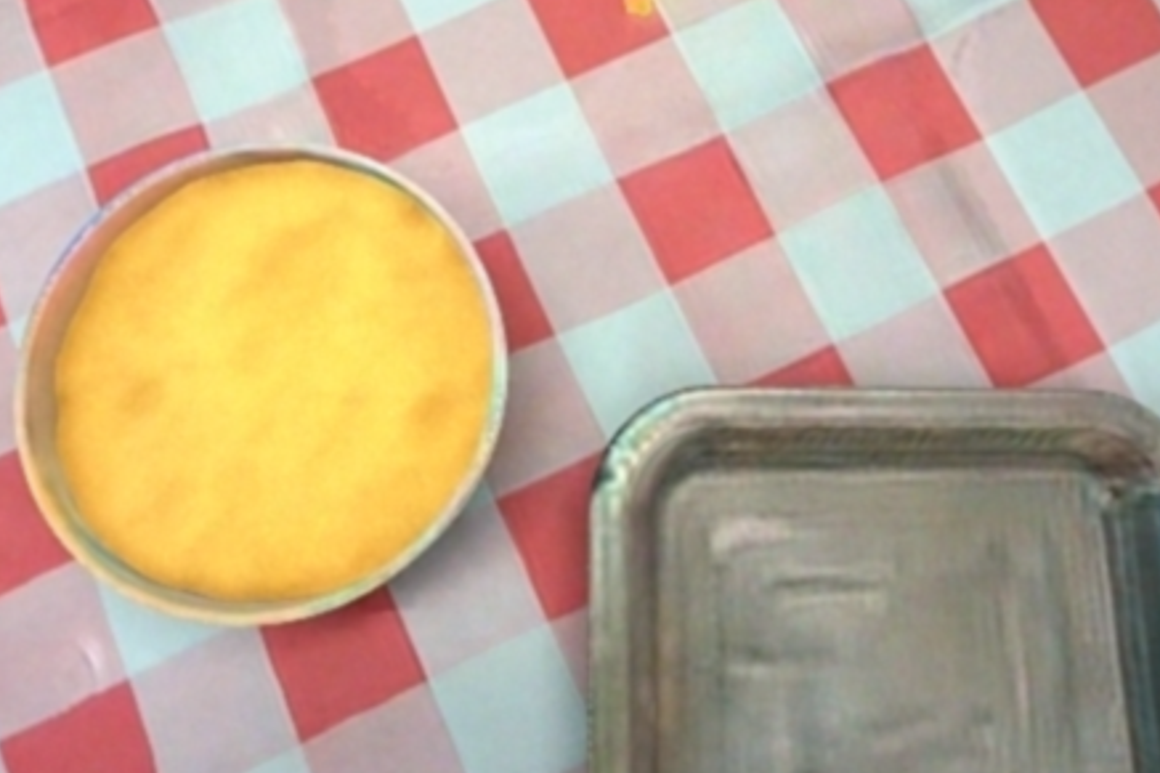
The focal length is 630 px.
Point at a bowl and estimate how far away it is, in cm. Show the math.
Pixel: (38, 471)
Opposite edges: (154, 172), (364, 592)
Apparent span = √((364 − 154)² + (592 − 172)²) = 470 px
Real span ≈ 11.6 cm
Distance from the camera = focal length × real span / apparent span = 630 × 11.6 / 470 = 15.5 cm
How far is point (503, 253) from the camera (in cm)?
20.9
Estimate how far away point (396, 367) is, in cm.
15.8
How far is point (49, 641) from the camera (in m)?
0.191
